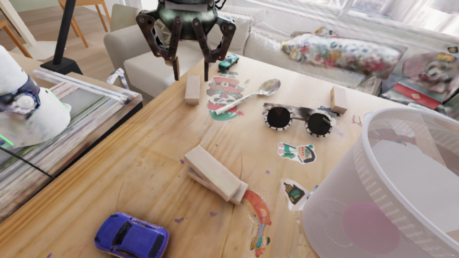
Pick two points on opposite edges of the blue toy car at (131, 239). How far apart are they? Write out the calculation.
Real size ≈ 6.8 cm
Edges: (99, 227), (164, 251)
Size in the image = √((164 - 99)² + (251 - 227)²) = 69 px
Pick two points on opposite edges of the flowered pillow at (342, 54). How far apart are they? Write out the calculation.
Real size ≈ 21.4 cm
Edges: (340, 68), (347, 37)
Size in the image = √((347 - 340)² + (68 - 37)²) = 32 px
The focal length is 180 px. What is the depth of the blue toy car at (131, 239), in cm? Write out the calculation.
Depth = focal length · real size / size in the image = 180 · 6.8 / 69 = 17.7 cm
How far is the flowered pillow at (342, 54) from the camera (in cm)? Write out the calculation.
Depth = focal length · real size / size in the image = 180 · 21.4 / 32 = 120.4 cm
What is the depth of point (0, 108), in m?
0.39
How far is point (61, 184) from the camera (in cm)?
21.2
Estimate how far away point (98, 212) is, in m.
0.20
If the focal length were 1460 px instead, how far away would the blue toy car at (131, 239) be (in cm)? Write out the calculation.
Depth = focal length · real size / size in the image = 1460 · 6.8 / 69 = 143.9 cm
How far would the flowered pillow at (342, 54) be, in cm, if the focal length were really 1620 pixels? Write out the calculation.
Depth = focal length · real size / size in the image = 1620 · 21.4 / 32 = 1083.4 cm
